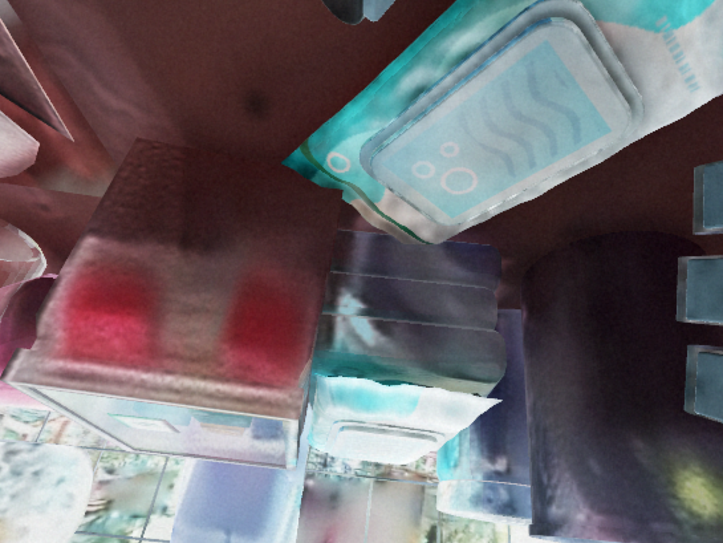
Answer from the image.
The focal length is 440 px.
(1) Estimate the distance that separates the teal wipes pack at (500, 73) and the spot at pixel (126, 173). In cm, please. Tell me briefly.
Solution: Straight line: 17.0cm.
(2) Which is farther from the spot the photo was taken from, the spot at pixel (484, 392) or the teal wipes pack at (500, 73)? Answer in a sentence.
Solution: The spot at pixel (484, 392) is deeper.
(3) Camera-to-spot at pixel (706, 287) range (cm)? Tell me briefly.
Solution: About 14.4cm.
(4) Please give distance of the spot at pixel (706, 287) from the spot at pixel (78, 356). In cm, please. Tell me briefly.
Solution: Straight line: 22.6cm.
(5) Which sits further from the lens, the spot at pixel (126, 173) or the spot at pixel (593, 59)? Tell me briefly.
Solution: The spot at pixel (126, 173), I'd say.
